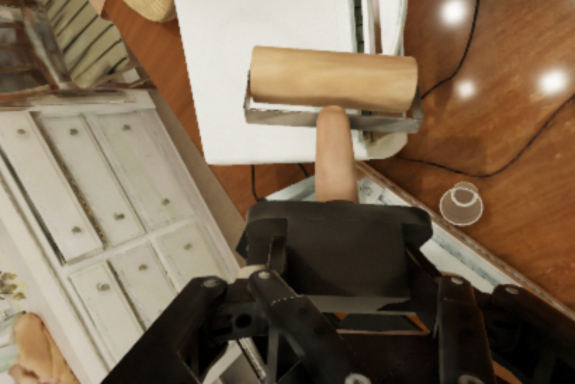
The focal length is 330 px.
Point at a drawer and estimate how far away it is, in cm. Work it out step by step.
Pixel: (118, 224)
Opposite edges: (61, 116), (129, 241)
Size in pixels = sqrt((129 - 61)**2 + (241 - 116)**2) = 142 px
True size ~ 64.5 cm
Depth = focal length * true size / size in pixels = 330 * 64.5 / 142 = 149.9 cm
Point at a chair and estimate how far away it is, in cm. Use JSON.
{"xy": [83, 31], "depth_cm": 132.4}
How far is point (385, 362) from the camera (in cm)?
8.7
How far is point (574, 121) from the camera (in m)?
0.398
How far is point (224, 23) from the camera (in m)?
0.361
